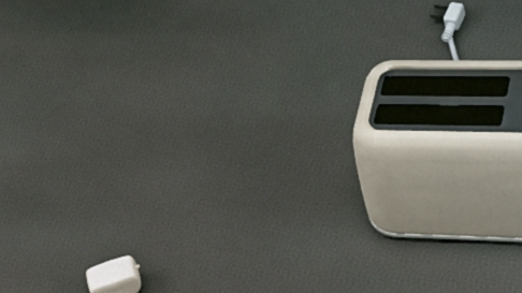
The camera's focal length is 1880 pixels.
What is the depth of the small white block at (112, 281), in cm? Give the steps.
Physical size: about 6.2 cm
Edges: (89, 290), (139, 273)
Size in the image = sqrt((139 - 89)^2 + (290 - 273)^2) = 53 px
Distance from the camera = focal length * physical size / size in the image = 1880 * 6.2 / 53 = 219.9 cm
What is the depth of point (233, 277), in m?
2.188
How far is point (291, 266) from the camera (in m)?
2.173
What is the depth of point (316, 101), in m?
2.318
